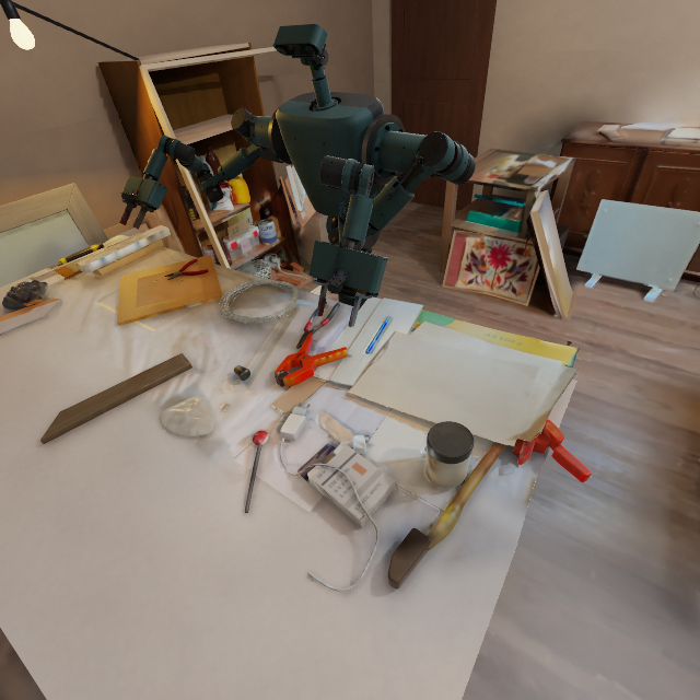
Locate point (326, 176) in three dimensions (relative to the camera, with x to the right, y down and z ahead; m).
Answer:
(-0.046, -0.337, 0.776)

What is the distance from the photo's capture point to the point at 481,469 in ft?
2.024

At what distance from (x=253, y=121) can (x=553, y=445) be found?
130.1 centimetres

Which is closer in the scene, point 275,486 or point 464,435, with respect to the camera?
point 464,435

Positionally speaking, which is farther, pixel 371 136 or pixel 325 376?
pixel 371 136

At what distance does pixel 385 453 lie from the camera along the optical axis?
670mm

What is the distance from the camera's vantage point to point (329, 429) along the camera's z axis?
709 mm

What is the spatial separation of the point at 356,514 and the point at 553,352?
510 mm

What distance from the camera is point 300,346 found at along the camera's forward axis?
898mm

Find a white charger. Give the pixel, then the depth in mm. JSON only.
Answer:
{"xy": [290, 428], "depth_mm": 699}

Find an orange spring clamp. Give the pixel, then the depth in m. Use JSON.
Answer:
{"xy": [291, 360], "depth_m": 0.836}

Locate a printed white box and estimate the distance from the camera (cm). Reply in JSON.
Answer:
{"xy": [369, 487], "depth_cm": 59.7}

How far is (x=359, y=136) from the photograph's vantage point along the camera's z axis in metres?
1.011

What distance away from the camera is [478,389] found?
736 mm

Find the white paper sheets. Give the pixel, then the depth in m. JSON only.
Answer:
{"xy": [415, 372], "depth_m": 0.795}

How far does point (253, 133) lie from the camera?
1322mm

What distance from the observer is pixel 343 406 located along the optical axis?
0.757 m

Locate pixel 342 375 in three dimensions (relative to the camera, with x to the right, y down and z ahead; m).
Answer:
(-0.014, 0.052, 0.804)

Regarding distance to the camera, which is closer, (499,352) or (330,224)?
(499,352)

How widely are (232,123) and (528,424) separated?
1.308 meters

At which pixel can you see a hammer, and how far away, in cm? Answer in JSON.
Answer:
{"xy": [412, 549], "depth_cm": 52.7}

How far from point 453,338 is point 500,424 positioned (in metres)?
0.255
